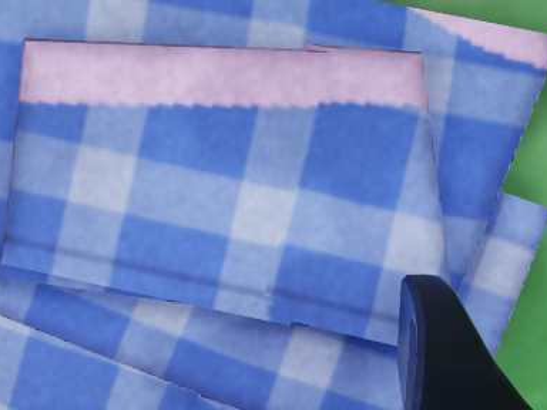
The depth at the surface at (493,137) is 166 millimeters.
The Euclidean distance from the surface at (57,198) to the surface at (305,311) measures 66 millimeters.
A string stretched from the surface at (482,242) to the surface at (326,276) would measure 45 millimeters.
The estimated depth of the surface at (326,276) from the camera is 157 millimeters.
Relative to the camera, the surface at (281,377) sits at a depth of 172 millimeters.
The surface at (57,198) appears at a camera distance of 153 millimeters.
